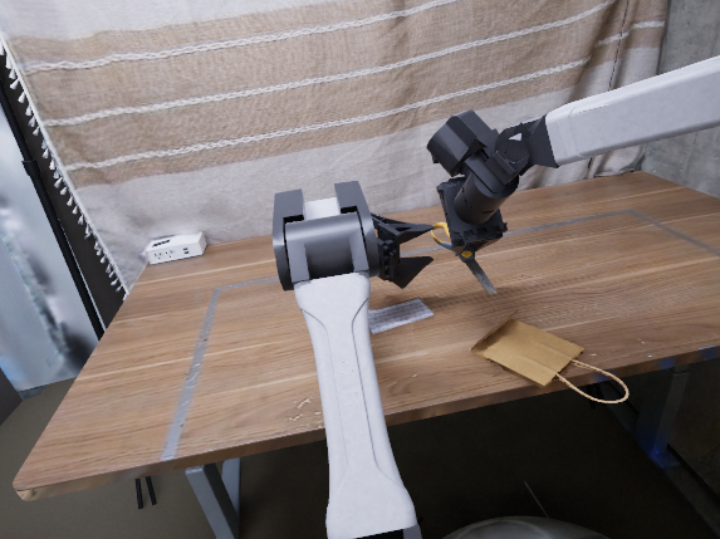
Operator: From this vantage point, how far off is the white box at (194, 241) in metres?
Robot: ~1.142 m
Operator: Is the white rectangular packet at (414, 310) set back farther from the camera than the scissors at (478, 272)?
Robot: yes
Operator: Can you tell me whether the brown paper bag at (552, 358) or the surface at (464, 473) is closer to the camera?
Robot: the brown paper bag at (552, 358)
Operator: Has the surface at (563, 209) got more than 0.6 m of space between it and the camera?
Robot: yes
Operator: Could you estimate how far the surface at (332, 79) is from the camera in metres?
Robot: ~1.069 m
Operator: If you measured straight from the brown paper bag at (552, 358) to the scissors at (478, 272) with a ruler, what would you get in metres?
Robot: ~0.170 m
Operator: i need the depth for the surface at (677, 530)
(in metres)
Robot: ~1.218 m
